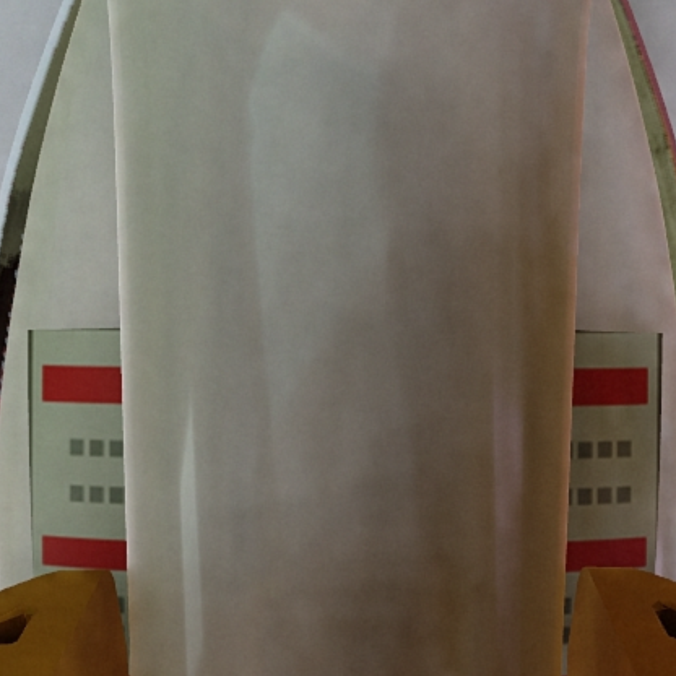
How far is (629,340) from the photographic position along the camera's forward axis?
0.128m

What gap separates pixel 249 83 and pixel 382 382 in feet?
0.064

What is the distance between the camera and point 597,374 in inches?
4.99

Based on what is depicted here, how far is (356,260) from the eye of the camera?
6.8 centimetres

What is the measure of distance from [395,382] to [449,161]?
14 millimetres

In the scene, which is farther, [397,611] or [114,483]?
[114,483]

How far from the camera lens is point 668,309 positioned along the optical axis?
0.432 ft

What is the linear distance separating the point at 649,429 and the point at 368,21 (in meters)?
0.077

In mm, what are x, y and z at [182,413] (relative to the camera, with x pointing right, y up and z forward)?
(-10, -5, 70)

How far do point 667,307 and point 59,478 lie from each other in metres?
0.073

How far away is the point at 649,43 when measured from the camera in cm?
21.1

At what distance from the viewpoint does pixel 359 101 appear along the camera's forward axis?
67 millimetres

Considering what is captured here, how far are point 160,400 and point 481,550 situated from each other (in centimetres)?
2.2

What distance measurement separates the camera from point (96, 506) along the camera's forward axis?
127 mm

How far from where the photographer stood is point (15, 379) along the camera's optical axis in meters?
0.132

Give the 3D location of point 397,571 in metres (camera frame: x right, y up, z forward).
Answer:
(0.004, -0.015, 0.069)

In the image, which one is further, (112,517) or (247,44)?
(112,517)

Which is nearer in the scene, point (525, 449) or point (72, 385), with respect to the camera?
point (525, 449)

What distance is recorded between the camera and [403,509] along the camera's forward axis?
6.9cm

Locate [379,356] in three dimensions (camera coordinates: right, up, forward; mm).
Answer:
(3, -1, 68)
